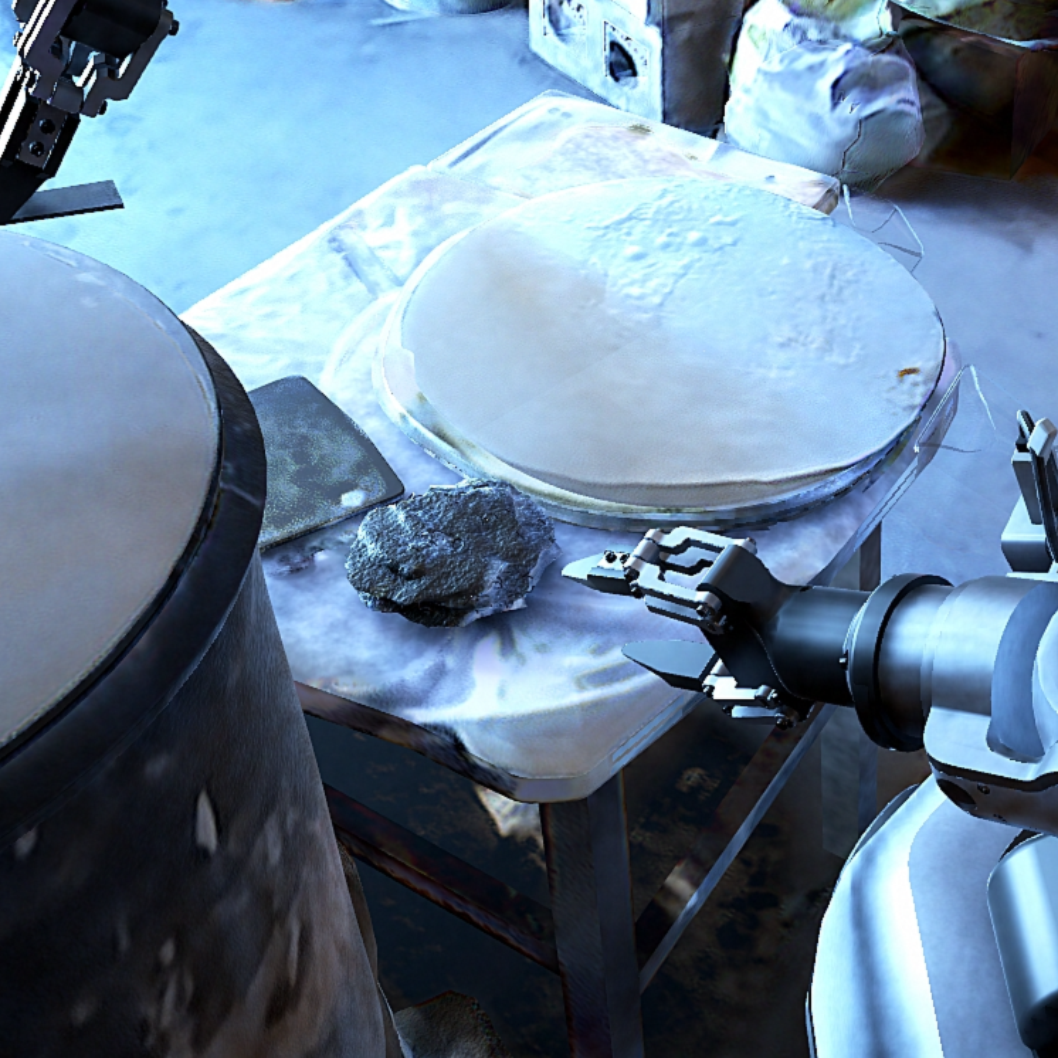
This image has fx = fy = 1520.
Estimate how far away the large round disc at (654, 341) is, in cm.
106.0
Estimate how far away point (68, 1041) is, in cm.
58.1
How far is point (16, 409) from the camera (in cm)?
60.8
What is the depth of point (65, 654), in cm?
51.8
